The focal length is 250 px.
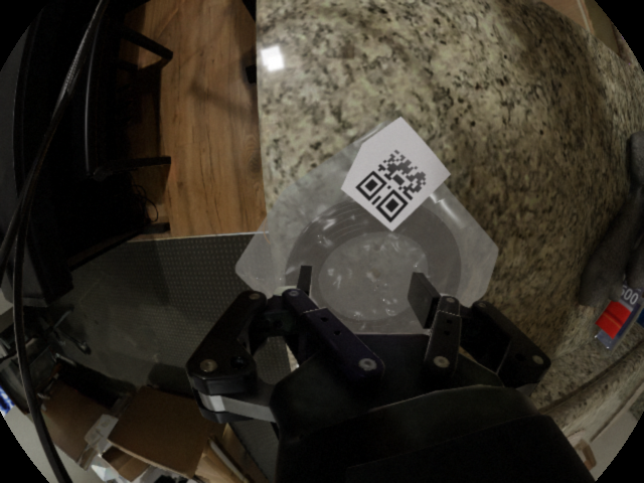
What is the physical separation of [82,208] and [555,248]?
150.1 cm

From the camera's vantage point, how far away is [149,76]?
0.841 meters

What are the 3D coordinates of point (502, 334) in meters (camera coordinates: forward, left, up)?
(0.090, -0.084, -0.043)

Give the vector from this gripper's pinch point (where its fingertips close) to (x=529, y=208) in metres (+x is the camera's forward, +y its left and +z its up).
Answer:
(0.000, -0.161, 0.055)

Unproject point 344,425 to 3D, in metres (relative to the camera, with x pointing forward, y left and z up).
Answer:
(0.038, -0.004, -0.034)

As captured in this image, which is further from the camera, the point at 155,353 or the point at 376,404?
the point at 155,353

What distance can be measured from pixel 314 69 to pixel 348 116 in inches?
1.67

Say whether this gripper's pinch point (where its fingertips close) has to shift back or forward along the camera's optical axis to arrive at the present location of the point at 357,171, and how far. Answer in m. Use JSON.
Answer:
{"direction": "back", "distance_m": 0.032}

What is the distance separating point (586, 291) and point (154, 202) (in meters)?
1.471

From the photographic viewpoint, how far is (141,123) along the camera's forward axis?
918 mm

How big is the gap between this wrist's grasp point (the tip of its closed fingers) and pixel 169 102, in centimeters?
123.1

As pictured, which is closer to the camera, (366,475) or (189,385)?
(366,475)

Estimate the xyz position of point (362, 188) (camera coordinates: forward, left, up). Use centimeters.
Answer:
(14.2, -2.4, 3.1)

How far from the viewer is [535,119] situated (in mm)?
145

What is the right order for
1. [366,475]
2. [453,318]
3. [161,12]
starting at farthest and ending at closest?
1. [161,12]
2. [453,318]
3. [366,475]

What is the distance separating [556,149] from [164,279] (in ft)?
5.000

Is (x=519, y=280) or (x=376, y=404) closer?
(x=376, y=404)

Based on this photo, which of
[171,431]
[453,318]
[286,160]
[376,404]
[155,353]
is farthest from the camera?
[155,353]

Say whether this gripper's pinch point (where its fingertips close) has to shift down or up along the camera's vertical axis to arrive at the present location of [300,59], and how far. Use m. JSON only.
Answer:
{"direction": "up", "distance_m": 0.153}

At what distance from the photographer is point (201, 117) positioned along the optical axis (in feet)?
3.021

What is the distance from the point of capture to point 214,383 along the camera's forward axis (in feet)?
0.205

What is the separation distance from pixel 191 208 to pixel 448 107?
1143mm

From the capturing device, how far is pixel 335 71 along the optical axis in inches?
5.79

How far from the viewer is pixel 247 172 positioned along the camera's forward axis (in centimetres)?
99.9

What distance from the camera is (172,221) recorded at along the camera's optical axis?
107.5cm

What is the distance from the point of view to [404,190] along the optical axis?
142mm

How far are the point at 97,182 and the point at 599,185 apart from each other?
1629 millimetres
